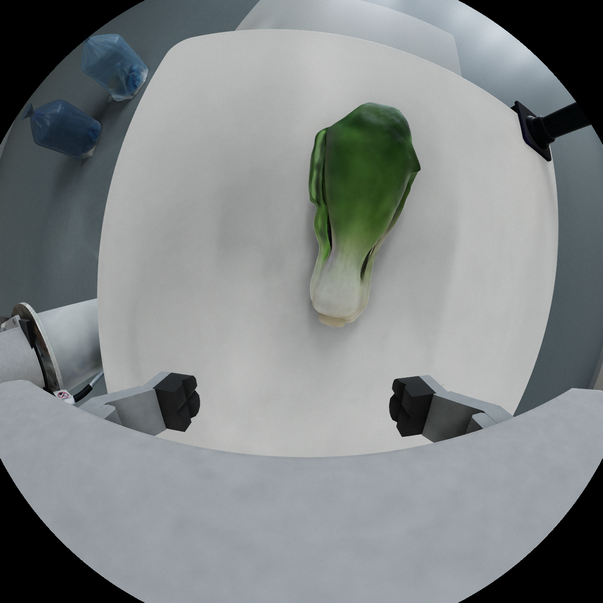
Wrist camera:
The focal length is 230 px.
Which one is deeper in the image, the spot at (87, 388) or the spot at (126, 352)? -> spot at (87, 388)
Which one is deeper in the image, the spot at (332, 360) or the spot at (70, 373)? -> spot at (70, 373)
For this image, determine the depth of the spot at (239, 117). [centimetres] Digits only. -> 17.0
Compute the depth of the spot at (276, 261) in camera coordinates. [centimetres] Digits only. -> 19.4
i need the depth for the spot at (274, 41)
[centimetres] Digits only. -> 14.9
